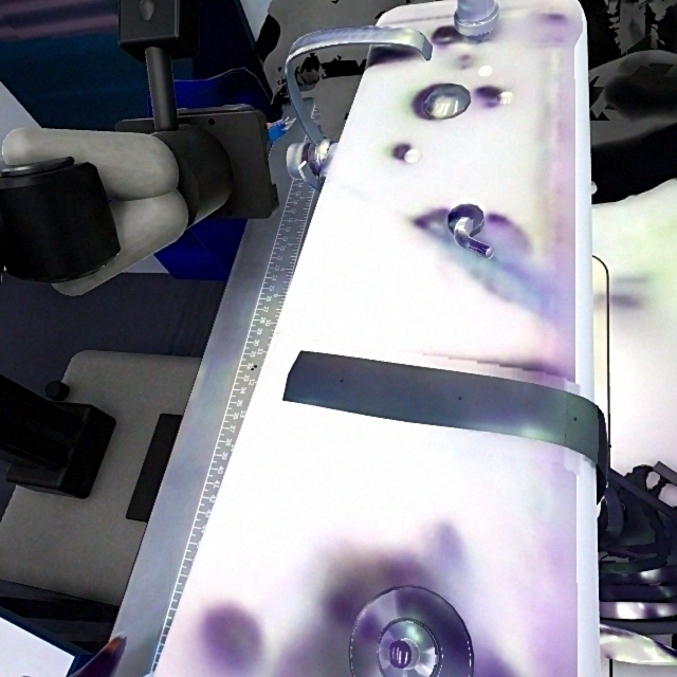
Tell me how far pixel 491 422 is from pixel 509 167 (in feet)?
0.276

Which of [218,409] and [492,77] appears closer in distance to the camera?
[492,77]

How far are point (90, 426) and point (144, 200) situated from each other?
840mm

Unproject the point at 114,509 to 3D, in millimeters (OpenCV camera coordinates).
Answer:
(-405, 309, 1015)

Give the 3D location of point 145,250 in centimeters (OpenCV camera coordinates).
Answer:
(-10.8, -4.9, 31.4)

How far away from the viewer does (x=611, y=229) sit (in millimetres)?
407

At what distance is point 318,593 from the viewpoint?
0.131 metres

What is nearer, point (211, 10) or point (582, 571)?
point (582, 571)

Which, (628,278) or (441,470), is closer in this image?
(441,470)

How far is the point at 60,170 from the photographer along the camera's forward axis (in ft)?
0.869

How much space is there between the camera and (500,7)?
21.1cm

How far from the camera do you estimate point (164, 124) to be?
327mm

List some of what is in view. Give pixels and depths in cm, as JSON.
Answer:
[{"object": "white sewing machine", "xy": [498, 289], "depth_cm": 15.6}, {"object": "dark draped strap", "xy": [537, 410], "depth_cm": 13.7}]

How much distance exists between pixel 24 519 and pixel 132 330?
21.94 inches

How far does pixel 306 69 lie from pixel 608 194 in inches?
12.44

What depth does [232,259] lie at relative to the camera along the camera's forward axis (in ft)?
4.028

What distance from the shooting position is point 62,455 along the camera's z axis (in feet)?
3.252

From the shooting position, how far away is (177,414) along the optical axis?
107.8cm
